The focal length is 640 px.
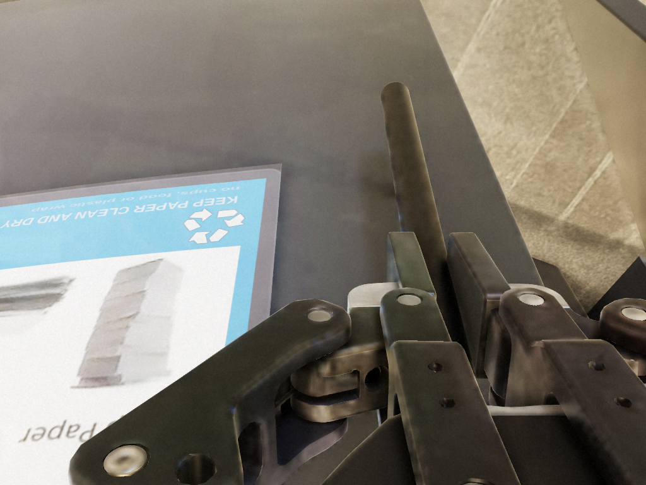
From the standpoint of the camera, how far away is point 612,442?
0.271 ft

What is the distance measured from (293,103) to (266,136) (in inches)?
1.47

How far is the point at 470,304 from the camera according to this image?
0.147 metres

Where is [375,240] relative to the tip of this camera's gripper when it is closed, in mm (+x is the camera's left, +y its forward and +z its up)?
(9, 66, 7)

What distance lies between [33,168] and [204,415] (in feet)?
0.896

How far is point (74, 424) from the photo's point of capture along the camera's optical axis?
183mm

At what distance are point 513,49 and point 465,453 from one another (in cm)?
69.3

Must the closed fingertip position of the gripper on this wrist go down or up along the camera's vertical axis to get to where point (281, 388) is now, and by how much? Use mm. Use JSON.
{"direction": "down", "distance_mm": 23}

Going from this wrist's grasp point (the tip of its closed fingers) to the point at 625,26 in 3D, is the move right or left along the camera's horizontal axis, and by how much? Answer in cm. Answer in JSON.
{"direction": "right", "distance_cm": 19.3}

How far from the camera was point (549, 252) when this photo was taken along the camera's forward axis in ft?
2.884

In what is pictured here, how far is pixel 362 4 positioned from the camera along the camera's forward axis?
0.463 metres

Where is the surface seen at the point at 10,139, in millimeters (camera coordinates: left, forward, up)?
(176, 358, 58)

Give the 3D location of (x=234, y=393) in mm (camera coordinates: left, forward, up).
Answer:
(14, 99, -23)

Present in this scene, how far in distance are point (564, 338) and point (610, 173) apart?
2.510 ft

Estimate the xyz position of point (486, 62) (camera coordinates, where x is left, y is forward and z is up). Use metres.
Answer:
(-0.182, 0.711, 0.201)

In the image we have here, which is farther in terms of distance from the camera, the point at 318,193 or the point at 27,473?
the point at 318,193

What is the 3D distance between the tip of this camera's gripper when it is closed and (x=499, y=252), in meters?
0.061

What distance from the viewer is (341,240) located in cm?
24.2

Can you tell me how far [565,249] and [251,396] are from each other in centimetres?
84.8

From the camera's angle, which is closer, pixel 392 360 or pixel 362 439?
pixel 392 360

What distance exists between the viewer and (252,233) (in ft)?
0.809

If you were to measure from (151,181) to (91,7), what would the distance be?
34.9cm

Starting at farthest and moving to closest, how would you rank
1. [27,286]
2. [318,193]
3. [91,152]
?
[91,152] → [318,193] → [27,286]

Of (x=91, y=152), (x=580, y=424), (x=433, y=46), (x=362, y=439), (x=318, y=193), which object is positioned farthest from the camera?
(x=433, y=46)

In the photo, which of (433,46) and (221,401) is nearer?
(221,401)

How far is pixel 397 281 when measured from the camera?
5.77 inches

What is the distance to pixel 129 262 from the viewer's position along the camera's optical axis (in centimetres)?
24.1
